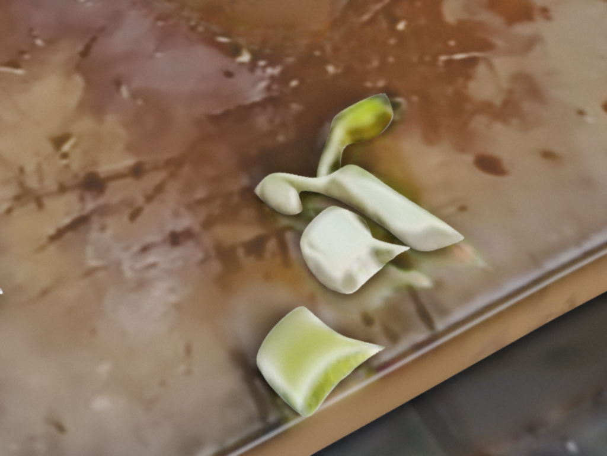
Please estimate how far the curled stem scrap near column 402, row 213 lies from the stem wedge near column 305, row 349. Tell me briefly.
Best guess: 2.2 inches.
Taking depth into account, what's the distance between the green stem scrap near column 380, row 113 and point column 604, row 312? Answer in a sentence.
It's about 3.6 inches.
What depth does the camera see the stem wedge near column 305, row 349 at? Answer in a sentence.
I'd say 18.8 inches.
How far away from the viewer does the curled stem scrap near column 402, row 213 sit? Tell me briefly.
About 19.8 inches from the camera.
